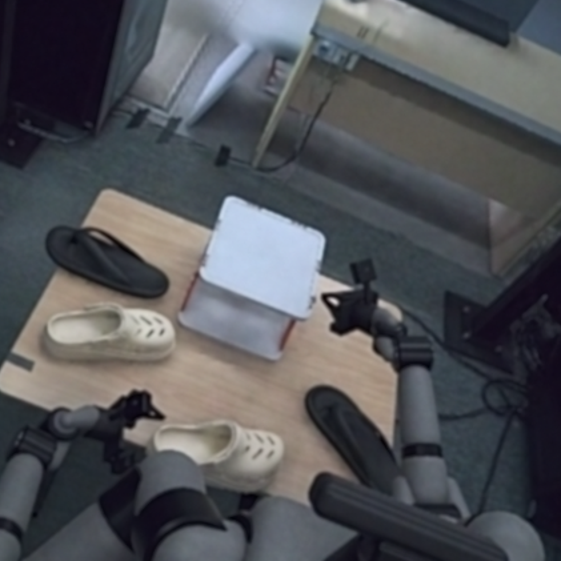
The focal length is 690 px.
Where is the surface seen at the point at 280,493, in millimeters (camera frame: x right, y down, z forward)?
(-1, 405, 1333)

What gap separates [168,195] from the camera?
2607 mm

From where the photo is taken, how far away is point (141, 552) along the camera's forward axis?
68.6 cm

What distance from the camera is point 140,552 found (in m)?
0.690

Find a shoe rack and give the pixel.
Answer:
(243, 260)

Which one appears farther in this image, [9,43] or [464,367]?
[464,367]

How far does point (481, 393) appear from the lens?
2.573 metres

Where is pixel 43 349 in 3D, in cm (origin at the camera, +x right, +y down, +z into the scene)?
(-46.2, 13.5, 132.4)

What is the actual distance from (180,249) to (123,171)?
110.0 centimetres

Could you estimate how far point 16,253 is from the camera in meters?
2.188

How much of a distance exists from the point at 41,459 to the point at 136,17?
1.989 m

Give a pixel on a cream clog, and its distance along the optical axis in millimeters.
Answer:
(140, 340), 1347 millimeters

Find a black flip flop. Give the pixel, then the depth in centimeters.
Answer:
(105,268), 145.1 centimeters

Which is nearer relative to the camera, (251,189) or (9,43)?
(9,43)

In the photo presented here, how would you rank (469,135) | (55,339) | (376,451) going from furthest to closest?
(469,135) > (376,451) > (55,339)

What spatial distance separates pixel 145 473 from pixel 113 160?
6.592ft

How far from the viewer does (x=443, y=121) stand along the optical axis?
8.599ft

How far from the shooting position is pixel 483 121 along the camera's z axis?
2.589 metres

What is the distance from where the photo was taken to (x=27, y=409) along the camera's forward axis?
1889 millimetres

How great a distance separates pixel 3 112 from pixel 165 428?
1703 mm
